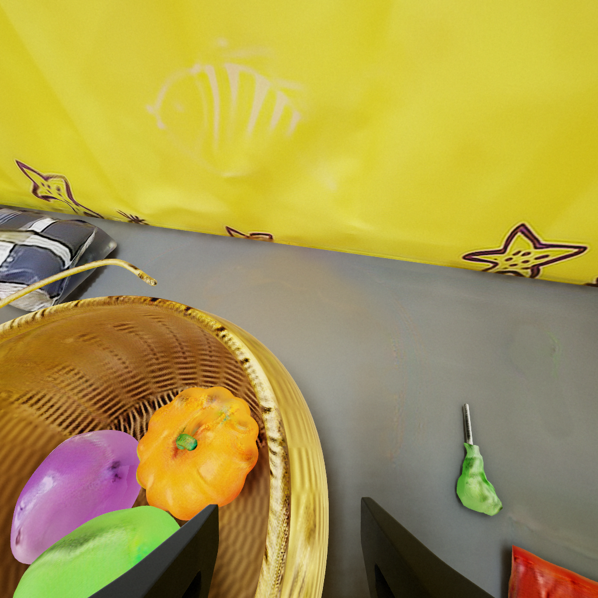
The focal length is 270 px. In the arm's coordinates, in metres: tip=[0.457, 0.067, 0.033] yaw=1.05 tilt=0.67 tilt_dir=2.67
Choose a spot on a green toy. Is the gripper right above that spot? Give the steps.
Green toy: at (469, 489)
Where the gripper would land: (293, 515)
Offset right in the image ≈ 0.121 m
Offset up in the image ≈ 0.010 m
Image right, in the arm's axes = (cos(yaw), sin(yaw)) = (cos(1.05), sin(1.05)) = (0.498, 0.867)
Image up, in the arm's axes = (-sin(yaw), cos(yaw)) = (-0.867, 0.498)
Move = offset right * image right + offset up * image up = 0.121 * (0.498, 0.867) + 0.010 * (-0.867, 0.498) = (0.052, 0.110) m
New position = tip + move = (0.457, 0.067) + (0.052, 0.110) = (0.509, 0.177) m
Length of the move = sqrt(0.052^2 + 0.110^2) = 0.122 m
Lined up (within 0.02 m)? 0.122 >= 0.02, so no
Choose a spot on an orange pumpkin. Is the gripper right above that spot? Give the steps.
Orange pumpkin: at (213, 466)
Where the gripper would land: (293, 515)
Offset right in the image ≈ -0.054 m
Offset up in the image ≈ 0.021 m
Image right, in the arm's axes = (cos(yaw), sin(yaw)) = (cos(1.05), sin(1.05)) = (0.498, 0.867)
Image up, in the arm's axes = (-sin(yaw), cos(yaw)) = (-0.867, 0.498)
Move = offset right * image right + offset up * image up = -0.054 * (0.498, 0.867) + 0.021 * (-0.867, 0.498) = (-0.045, -0.036) m
New position = tip + move = (0.457, 0.067) + (-0.045, -0.036) = (0.412, 0.031) m
Length of the move = sqrt((-0.045)^2 + (-0.036)^2) = 0.058 m
Lined up (within 0.02 m)? 0.058 >= 0.02, so no
